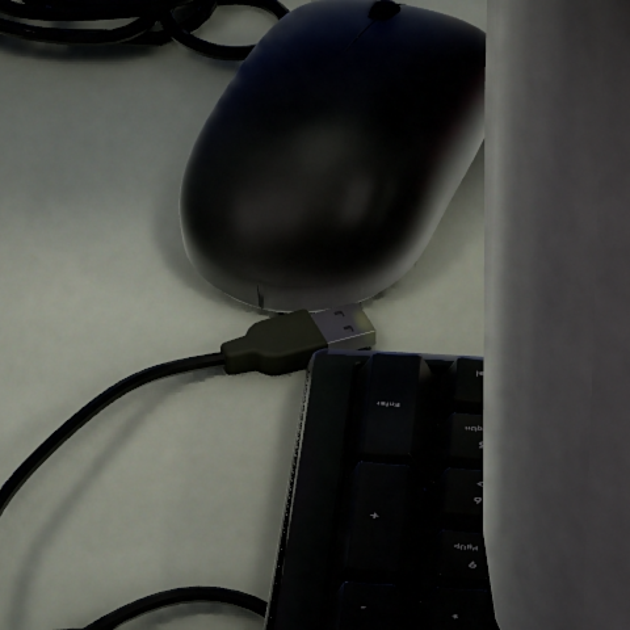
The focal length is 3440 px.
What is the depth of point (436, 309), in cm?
82.9
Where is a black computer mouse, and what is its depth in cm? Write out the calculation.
Position in the image: (351, 96)
Endpoints: (223, 91), (444, 211)
Size in pixels = sqrt((444 - 223)^2 + (211 - 91)^2) = 251 px
True size ≈ 6.2 cm
Distance = focal length * true size / size in pixels = 3440 * 6.2 / 251 = 85.0 cm
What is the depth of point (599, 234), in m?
0.316
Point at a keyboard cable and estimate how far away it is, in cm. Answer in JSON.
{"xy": [271, 337], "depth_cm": 81.2}
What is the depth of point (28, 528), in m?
0.776
